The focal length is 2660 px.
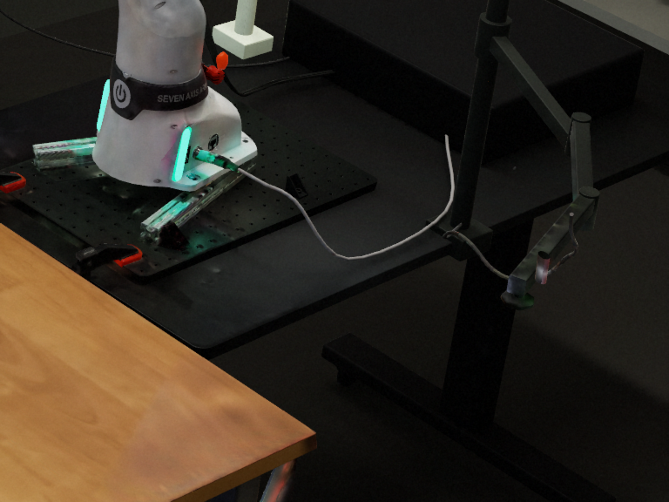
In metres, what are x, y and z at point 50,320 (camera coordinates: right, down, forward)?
(-0.337, 0.082, 3.153)

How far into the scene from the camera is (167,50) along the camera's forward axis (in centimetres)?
334.8

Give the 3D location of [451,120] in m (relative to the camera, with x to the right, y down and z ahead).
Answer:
(0.164, -0.182, 3.725)

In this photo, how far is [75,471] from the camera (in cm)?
289.6

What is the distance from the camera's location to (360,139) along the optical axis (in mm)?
3734

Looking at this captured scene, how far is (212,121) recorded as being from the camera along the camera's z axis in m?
3.453

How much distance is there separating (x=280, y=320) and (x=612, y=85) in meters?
0.812

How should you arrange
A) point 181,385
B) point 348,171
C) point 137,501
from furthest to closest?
point 348,171 → point 181,385 → point 137,501

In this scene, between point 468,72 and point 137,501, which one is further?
point 468,72

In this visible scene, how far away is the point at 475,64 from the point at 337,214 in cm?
37.7

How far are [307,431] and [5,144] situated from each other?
773mm

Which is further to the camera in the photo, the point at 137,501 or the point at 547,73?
the point at 547,73

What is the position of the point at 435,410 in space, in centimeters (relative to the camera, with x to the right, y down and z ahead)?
(16.7, 26.3, 437.5)

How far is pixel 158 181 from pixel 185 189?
37 millimetres

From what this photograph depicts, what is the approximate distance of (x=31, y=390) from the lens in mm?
3021

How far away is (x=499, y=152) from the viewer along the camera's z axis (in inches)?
146.69

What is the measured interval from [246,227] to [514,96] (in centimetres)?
48.0

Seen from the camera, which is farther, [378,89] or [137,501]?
[378,89]

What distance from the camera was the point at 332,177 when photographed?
11.807 ft

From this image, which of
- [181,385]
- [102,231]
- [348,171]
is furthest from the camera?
[348,171]

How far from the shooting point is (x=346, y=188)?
357.7 centimetres

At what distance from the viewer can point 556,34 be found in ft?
12.798

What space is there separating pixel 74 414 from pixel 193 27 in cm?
60.1
